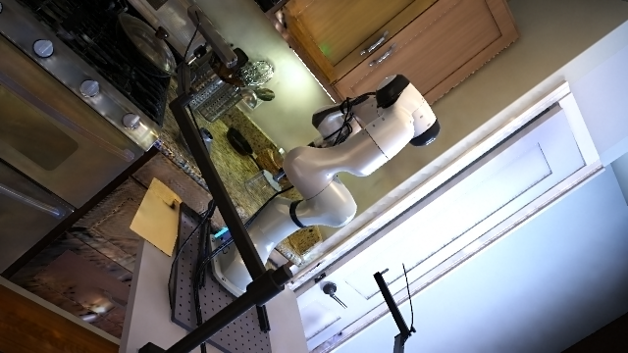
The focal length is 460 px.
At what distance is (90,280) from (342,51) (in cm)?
128.2

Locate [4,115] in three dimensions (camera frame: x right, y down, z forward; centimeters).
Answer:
(-84.7, -16.8, 125.1)

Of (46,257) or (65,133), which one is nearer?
(65,133)

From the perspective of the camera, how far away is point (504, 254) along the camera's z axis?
10.020 ft

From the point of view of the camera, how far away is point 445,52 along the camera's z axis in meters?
1.861

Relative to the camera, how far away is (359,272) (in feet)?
6.367

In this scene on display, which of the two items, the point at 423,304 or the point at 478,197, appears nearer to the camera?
the point at 478,197

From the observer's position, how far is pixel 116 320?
5.953 ft

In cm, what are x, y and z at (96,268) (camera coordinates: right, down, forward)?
(-79.2, 33.5, 166.7)

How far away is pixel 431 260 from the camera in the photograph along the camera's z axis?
2.010 metres

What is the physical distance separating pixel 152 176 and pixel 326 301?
36.58 inches

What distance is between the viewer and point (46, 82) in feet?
4.038

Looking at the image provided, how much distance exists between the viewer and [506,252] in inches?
120.00

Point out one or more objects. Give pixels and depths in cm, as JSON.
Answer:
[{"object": "large pan", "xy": [143, 64], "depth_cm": 153.5}, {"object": "stove", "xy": [161, 90], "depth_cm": 162.0}, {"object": "door", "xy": [510, 166], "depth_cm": 180.6}, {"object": "yellow rectangular sheet", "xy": [163, 204], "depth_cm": 124.3}]

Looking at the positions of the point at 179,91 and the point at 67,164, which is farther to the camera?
the point at 67,164

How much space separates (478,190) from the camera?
1.840 m

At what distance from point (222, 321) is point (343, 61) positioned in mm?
1247

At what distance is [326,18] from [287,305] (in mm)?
1035
